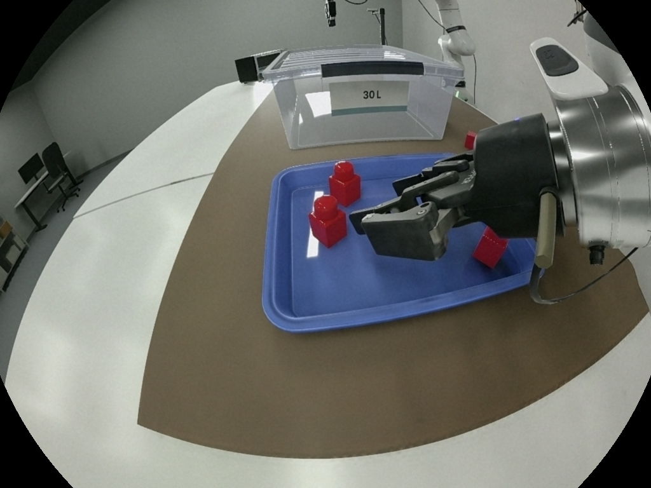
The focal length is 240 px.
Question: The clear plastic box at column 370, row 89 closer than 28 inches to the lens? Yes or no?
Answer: Yes.

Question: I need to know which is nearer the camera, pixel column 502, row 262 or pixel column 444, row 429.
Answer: Pixel column 444, row 429.

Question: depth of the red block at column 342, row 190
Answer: Approximately 12.4 inches.

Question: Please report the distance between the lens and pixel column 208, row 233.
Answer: Approximately 13.3 inches.

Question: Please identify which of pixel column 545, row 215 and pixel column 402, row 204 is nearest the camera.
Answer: Pixel column 545, row 215.

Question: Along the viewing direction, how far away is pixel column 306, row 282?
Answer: Approximately 10.4 inches.

